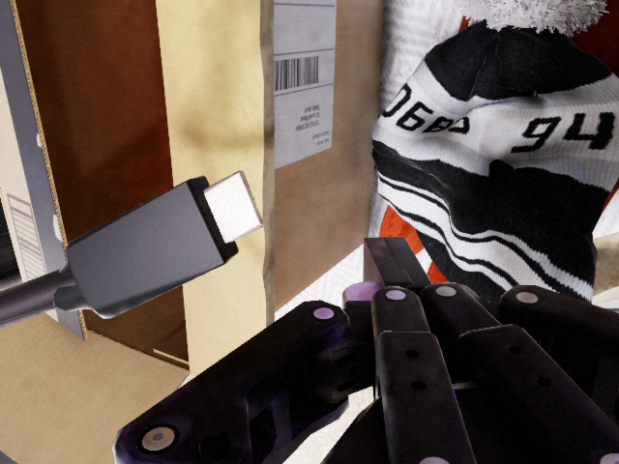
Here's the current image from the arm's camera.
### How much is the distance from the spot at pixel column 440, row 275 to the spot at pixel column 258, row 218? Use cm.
About 35.2 centimeters.

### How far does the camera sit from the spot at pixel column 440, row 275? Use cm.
About 40.3 centimeters.

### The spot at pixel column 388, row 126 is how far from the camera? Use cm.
About 36.4 centimeters.

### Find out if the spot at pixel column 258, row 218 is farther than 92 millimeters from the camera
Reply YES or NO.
NO.

